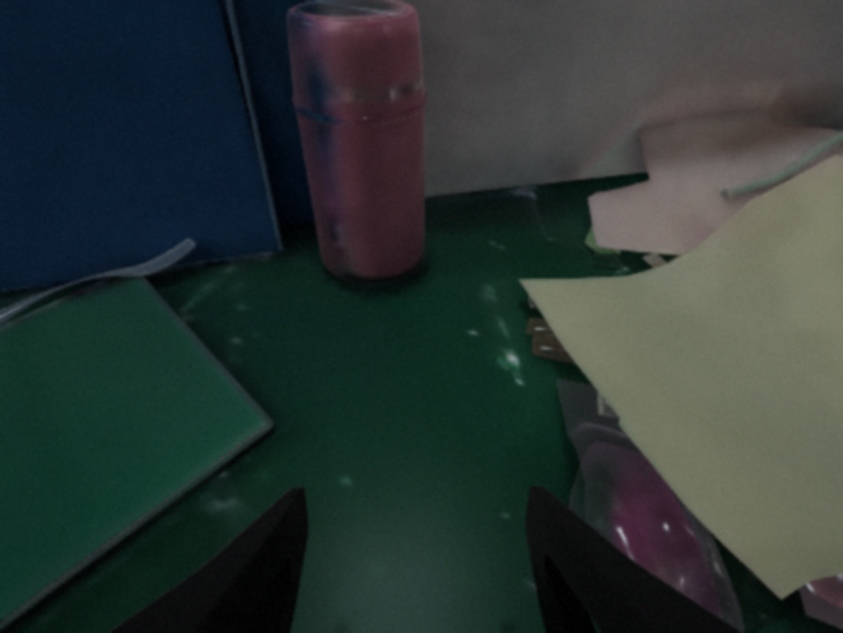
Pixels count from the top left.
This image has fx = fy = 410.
Aligning the fingers with the point at <554, 290>, as seen in the wrist camera, takes a vertical move of 0.5 centimetres up.
Compared with the jaws, the light green flexible stick located at <801, 160> is off to the right.
Seen from the camera, the pink thermos bottle located at <369, 241> lies at a depth of 25.0 centimetres.
In the plane normal to the approach direction, the tool must move to align with the pink thermos bottle located at <369, 241> by 2.7 centimetres left and 3.3 centimetres up.
